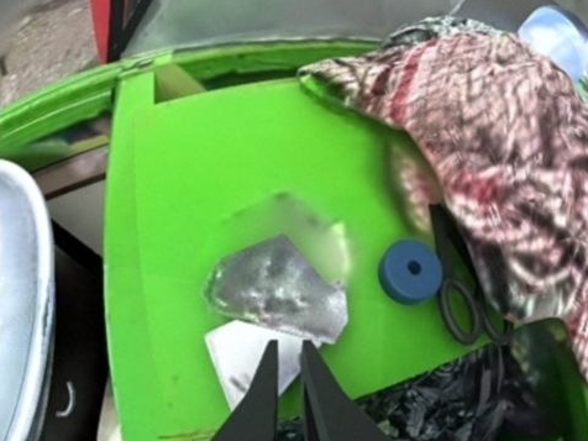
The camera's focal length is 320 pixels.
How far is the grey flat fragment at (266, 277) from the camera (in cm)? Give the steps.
True span ≈ 6.2 cm
Edges: (215, 263), (345, 300)
Apparent span = √((345 - 215)² + (300 - 263)²) = 135 px
Depth = focal length · true span / apparent span = 320 · 6.2 / 135 = 14.7 cm
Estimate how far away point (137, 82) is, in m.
0.23
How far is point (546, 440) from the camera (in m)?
0.16
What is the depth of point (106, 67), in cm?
23.0
